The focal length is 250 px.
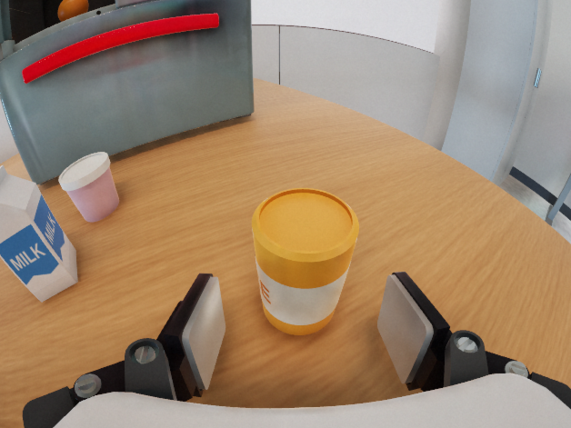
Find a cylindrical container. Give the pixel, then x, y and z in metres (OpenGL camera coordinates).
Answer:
[300,283], at (0.005, -0.026, -0.089)

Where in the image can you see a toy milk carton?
[45,253]

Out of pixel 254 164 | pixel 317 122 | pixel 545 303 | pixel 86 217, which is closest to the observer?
pixel 545 303

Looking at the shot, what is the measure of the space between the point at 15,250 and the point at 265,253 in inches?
6.80

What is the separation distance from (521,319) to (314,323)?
0.525 feet

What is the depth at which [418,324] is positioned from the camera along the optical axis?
0.067 m

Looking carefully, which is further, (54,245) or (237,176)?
(237,176)

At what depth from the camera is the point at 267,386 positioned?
102mm

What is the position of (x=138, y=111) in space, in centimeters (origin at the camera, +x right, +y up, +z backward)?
(-18.9, 13.2, -26.4)

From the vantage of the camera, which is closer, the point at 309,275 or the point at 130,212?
the point at 309,275

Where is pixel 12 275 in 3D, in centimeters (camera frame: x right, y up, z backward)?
(-26.7, -6.0, -13.1)

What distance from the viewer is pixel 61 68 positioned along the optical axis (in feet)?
0.565

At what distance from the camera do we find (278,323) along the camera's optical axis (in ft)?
0.389

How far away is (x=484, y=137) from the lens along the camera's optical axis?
1204 millimetres

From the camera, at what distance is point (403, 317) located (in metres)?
0.078

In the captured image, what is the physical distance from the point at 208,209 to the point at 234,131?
0.592 ft

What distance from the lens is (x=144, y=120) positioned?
0.902ft

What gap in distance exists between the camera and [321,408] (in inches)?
1.25

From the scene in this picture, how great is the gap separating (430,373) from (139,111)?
1.186ft
